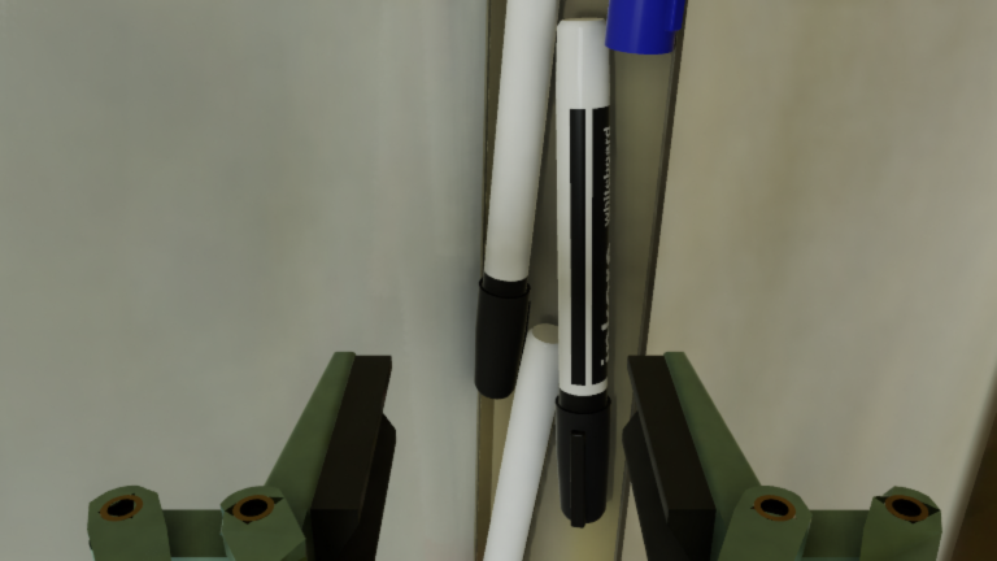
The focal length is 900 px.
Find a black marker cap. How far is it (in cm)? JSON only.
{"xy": [586, 498], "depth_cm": 25.0}
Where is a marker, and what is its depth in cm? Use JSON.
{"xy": [584, 112], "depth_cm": 21.3}
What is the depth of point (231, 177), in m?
0.196
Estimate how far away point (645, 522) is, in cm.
16.5
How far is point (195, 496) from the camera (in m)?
0.216
